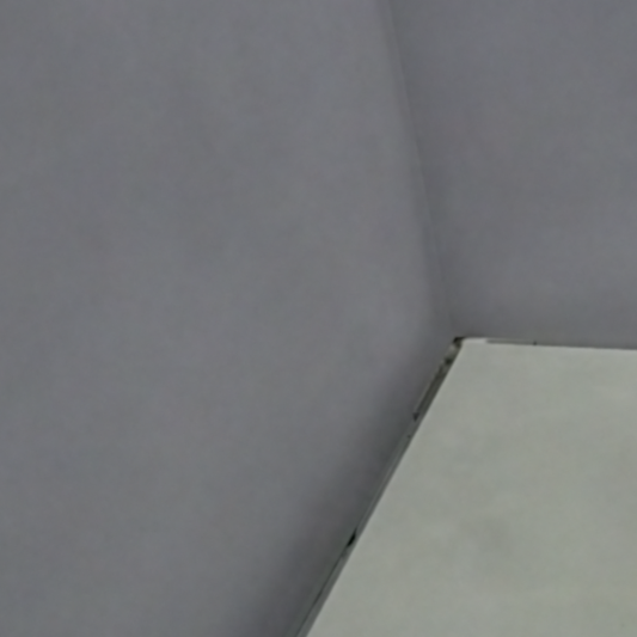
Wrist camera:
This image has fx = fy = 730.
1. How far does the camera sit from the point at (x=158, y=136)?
0.42 m
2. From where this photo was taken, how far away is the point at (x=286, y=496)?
0.54 m
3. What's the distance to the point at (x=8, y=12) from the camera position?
0.35 m
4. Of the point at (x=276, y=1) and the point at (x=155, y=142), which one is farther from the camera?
the point at (x=276, y=1)
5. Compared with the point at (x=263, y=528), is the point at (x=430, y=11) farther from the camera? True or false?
true
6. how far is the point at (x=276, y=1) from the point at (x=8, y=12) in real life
0.20 m
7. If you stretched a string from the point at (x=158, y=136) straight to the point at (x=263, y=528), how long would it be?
0.26 m
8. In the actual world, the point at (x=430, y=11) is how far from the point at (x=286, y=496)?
0.42 m
